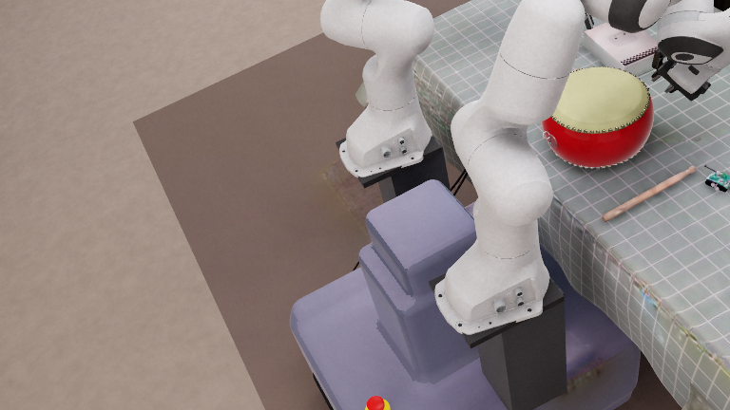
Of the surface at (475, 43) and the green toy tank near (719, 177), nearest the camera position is the green toy tank near (719, 177).
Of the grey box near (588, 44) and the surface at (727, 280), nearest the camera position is the surface at (727, 280).
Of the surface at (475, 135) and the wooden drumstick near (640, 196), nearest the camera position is the surface at (475, 135).
